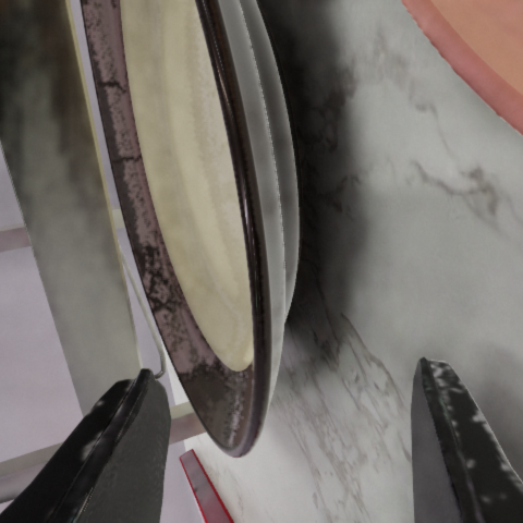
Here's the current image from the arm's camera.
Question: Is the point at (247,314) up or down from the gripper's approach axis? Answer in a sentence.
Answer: To aim directly at the point at (247,314), the end effector must shift, in its own frame, down.

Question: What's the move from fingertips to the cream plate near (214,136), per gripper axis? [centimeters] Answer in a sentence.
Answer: In the end effector's own frame, reaching the cream plate near (214,136) takes a move of 3.7 centimeters left, 2.8 centimeters up and 13.3 centimeters forward.

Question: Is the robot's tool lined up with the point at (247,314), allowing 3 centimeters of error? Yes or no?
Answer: No.

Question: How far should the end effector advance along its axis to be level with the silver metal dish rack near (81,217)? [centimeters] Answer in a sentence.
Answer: Depth-wise, along the approach, the silver metal dish rack near (81,217) lies in front of the fingers by 12.4 centimeters.

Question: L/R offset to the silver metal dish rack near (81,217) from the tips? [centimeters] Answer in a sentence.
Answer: Measured left/right from the fingertips, the silver metal dish rack near (81,217) sits 8.9 centimeters left.

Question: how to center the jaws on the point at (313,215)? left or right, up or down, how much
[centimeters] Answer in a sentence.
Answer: Depth aside, aligning with the point at (313,215) needs a move of 0.1 centimeters right and 1.5 centimeters up.

